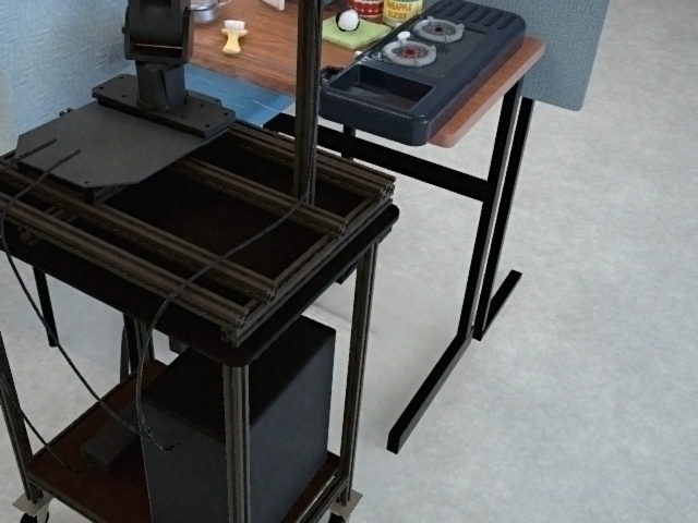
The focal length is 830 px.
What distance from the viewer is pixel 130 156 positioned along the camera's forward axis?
1027 mm

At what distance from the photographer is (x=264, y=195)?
1.020m

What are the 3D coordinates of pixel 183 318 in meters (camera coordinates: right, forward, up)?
(-0.178, 0.893, -0.062)

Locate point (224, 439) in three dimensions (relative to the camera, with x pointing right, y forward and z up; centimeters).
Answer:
(-15.7, 103.8, -22.4)

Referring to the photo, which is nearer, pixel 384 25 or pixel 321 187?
pixel 321 187

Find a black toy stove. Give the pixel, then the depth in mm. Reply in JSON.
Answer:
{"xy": [397, 77], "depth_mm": 1194}

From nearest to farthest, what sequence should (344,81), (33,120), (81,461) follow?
(344,81) → (81,461) → (33,120)

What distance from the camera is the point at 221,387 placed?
1.107m

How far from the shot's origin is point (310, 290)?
37.18 inches

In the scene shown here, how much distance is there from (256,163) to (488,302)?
84.9cm

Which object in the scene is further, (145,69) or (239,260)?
(145,69)

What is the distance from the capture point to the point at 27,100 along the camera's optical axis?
143.9cm

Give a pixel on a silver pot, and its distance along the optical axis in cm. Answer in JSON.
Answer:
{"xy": [202, 17], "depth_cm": 138.9}

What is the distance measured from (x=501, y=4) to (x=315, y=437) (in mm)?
816

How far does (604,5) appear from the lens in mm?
1380

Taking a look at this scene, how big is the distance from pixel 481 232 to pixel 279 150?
666 mm

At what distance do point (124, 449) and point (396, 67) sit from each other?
0.748 meters

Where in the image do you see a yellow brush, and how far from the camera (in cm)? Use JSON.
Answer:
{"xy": [230, 29], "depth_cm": 135.4}

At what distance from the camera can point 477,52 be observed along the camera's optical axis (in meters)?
1.279

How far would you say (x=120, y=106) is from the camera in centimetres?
111.5
